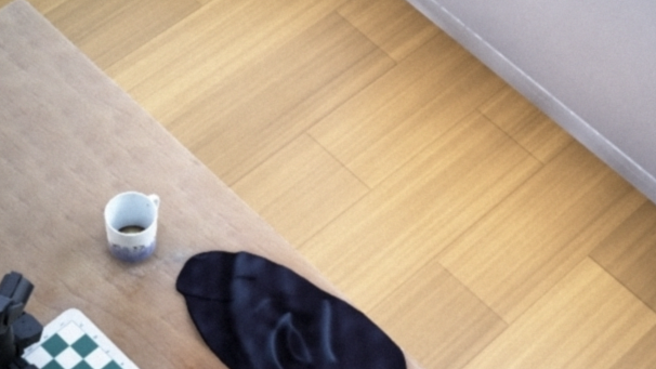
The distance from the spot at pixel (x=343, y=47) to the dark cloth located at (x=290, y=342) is 160 cm.
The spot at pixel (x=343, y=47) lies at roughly 429 cm from the camera.
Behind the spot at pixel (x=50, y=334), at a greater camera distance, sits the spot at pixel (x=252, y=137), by 122 cm.
